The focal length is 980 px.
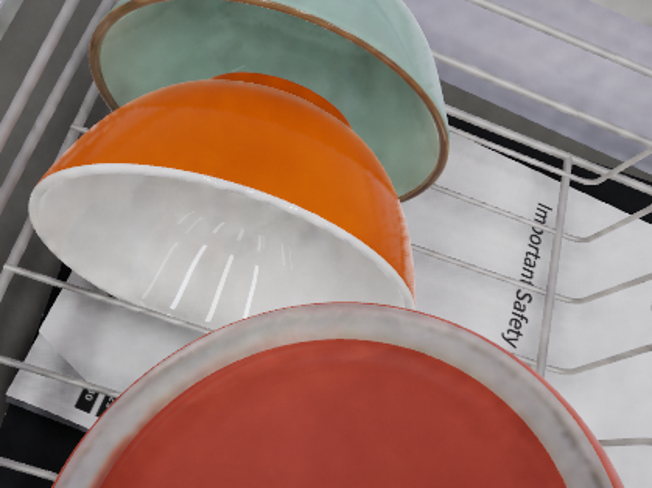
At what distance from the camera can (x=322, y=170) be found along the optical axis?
10.30 inches

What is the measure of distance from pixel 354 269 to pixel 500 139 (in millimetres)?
148

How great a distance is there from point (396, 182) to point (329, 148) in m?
0.091

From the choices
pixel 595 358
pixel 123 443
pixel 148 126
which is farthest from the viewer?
pixel 595 358

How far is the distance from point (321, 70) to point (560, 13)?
4.34 inches

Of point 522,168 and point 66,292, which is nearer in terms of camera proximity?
point 66,292

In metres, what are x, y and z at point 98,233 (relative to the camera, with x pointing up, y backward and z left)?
(0.003, -0.331, 0.074)

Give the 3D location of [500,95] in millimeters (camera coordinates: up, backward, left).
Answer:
(71, -461, -83)

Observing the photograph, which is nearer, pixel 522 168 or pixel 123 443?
pixel 123 443

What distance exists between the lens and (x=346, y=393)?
10.4 centimetres

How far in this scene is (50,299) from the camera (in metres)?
0.363

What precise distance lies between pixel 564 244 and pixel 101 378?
20.2 centimetres

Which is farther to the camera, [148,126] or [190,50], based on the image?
[190,50]

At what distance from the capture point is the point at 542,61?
43.3cm

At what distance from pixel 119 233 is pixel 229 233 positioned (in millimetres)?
39

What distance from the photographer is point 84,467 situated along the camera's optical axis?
3.93 inches

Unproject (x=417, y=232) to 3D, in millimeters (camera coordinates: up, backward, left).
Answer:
(5, -406, -38)

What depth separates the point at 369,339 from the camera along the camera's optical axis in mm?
105

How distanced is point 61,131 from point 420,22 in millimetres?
161

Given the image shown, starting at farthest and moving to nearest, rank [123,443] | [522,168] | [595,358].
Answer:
[522,168] → [595,358] → [123,443]

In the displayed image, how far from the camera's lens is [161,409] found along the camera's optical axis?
0.339ft

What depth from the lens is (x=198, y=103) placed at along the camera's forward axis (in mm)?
269

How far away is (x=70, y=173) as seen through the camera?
26.4 cm
